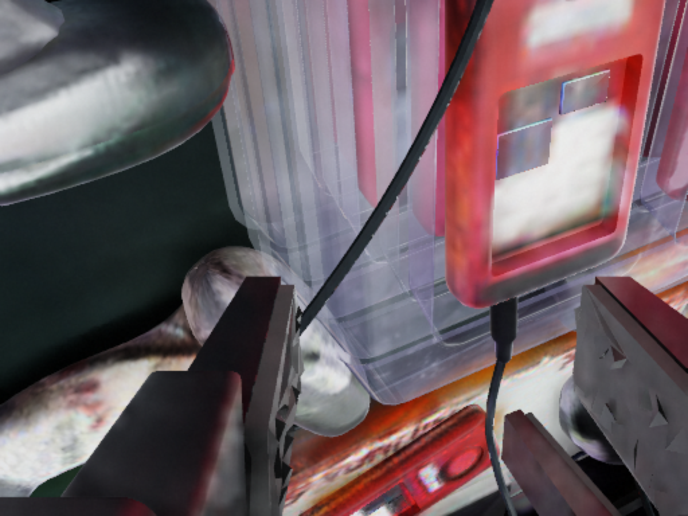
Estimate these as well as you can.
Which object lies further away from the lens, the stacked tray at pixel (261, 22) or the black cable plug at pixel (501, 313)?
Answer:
The black cable plug.
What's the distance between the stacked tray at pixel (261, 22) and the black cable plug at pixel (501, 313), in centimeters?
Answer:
9.6 cm.
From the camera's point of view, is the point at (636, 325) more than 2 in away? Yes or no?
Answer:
Yes.
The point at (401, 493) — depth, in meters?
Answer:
0.396 m.
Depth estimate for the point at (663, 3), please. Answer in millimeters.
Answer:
171 mm.
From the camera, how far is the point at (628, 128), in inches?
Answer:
7.4 in.
